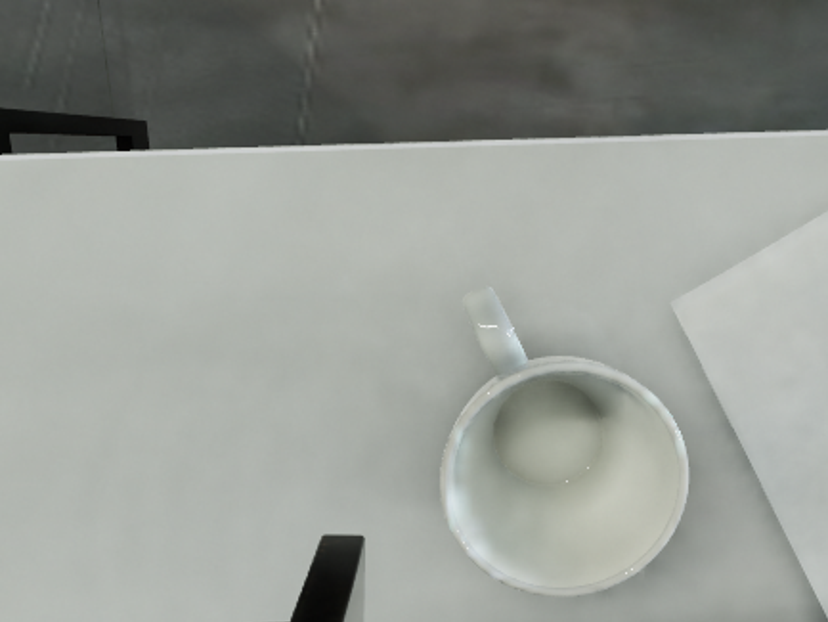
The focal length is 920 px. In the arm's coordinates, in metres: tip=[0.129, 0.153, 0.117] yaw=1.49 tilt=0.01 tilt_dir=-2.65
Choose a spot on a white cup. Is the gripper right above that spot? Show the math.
White cup: pixel (574, 471)
Where the gripper would land: (544, 407)
Gap right in the image ≈ 0.011 m
Gap up in the image ≈ -0.019 m
Image right, in the arm's axes = (cos(yaw), sin(yaw)) = (cos(1.49), sin(1.49)) = (0.081, 0.997)
Image up, in the arm's axes = (-sin(yaw), cos(yaw)) = (-0.997, 0.081)
Move = gap right · image right + gap up · image up = 0.011 · (0.081, 0.997) + (-0.019) · (-0.997, 0.081) = (0.020, 0.009) m
Goal = tip + move = (0.129, 0.153) + (0.020, 0.009) = (0.149, 0.162) m
Distance to move = √(0.020² + 0.009²) = 0.022 m
Lined up (within 0.02 m)? 0.022 ≥ 0.02, so no
